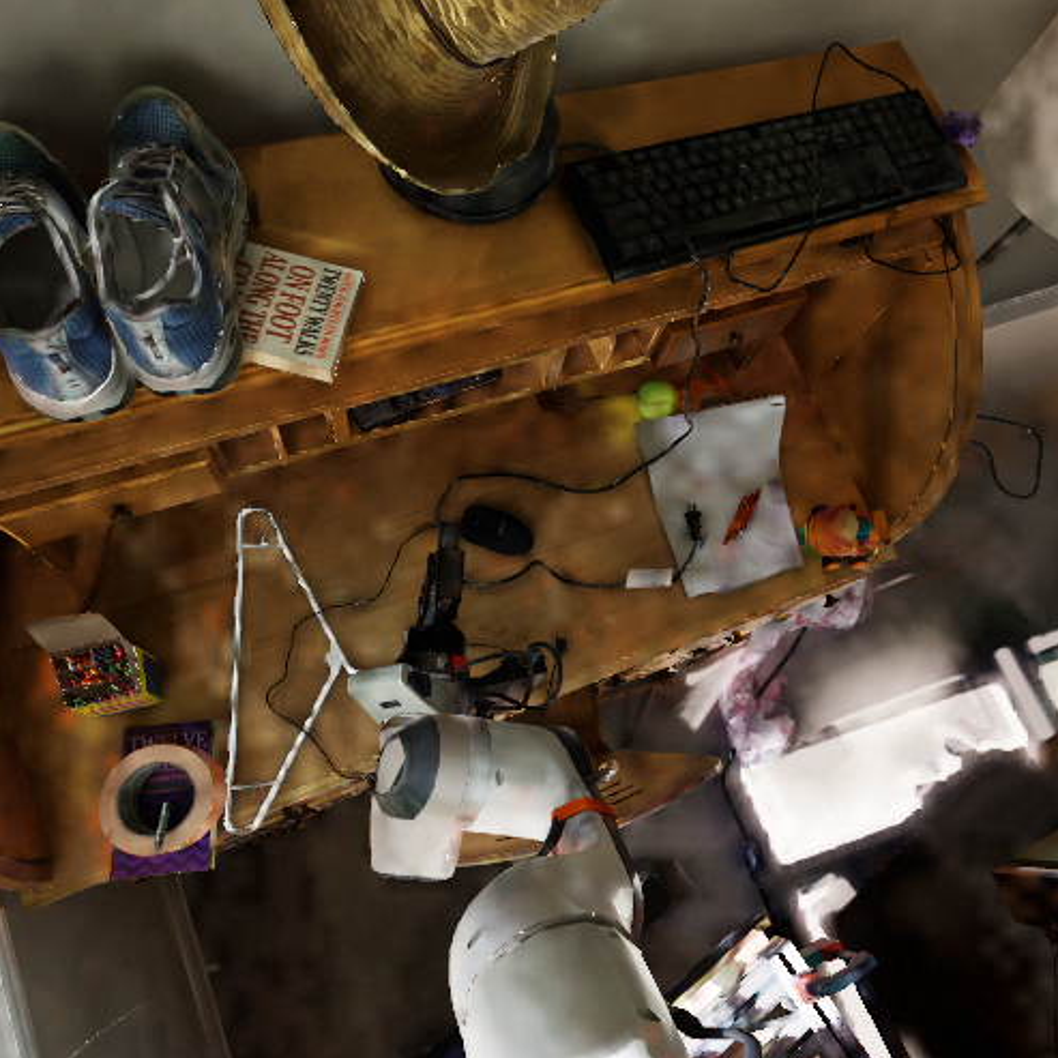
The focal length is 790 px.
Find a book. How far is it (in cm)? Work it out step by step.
Position in the image: (299, 307)
Edges: (275, 369), (304, 257)
Size in the image = sqrt((304 - 275)^2 + (369 - 257)^2) = 116 px
Real size: about 10.6 cm
Depth = focal length * real size / size in the image = 790 * 10.6 / 116 = 72.2 cm
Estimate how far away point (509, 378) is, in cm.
101.5
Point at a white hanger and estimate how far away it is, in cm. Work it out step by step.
Position in the image: (333, 659)
Edges: (231, 669), (336, 675)
Size in the image = sqrt((336 - 231)^2 + (675 - 669)^2) = 105 px
Real size: about 12.7 cm
Depth = focal length * real size / size in the image = 790 * 12.7 / 105 = 95.6 cm
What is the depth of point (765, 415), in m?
1.26
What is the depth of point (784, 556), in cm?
118.9
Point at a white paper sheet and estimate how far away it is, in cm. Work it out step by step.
Position in the image: (735, 458)
Edges: (711, 409), (746, 585)
Size in the image = sqrt((746 - 711)^2 + (585 - 409)^2) = 179 px
Real size: about 27.4 cm
Depth = focal length * real size / size in the image = 790 * 27.4 / 179 = 120.9 cm
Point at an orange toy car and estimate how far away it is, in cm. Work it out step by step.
Position in the image: (827, 533)
Edges: (800, 539), (890, 532)
Size in the image = sqrt((890 - 800)^2 + (539 - 532)^2) = 90 px
Real size: about 12.9 cm
Depth = focal length * real size / size in the image = 790 * 12.9 / 90 = 113.2 cm
